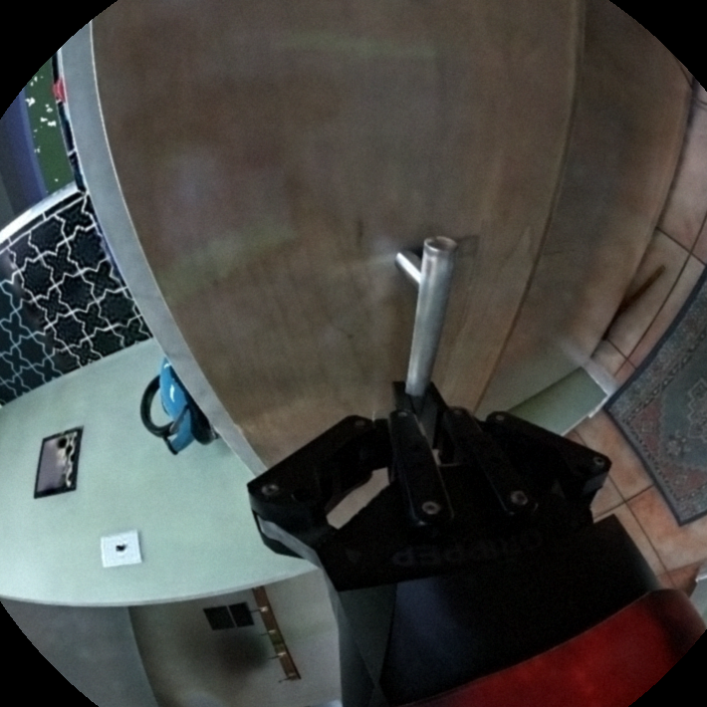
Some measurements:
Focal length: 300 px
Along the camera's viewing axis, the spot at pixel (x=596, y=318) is 512 mm out.
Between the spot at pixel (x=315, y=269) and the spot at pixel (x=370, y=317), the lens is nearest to the spot at pixel (x=315, y=269).
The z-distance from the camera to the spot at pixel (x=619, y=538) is 31 mm.
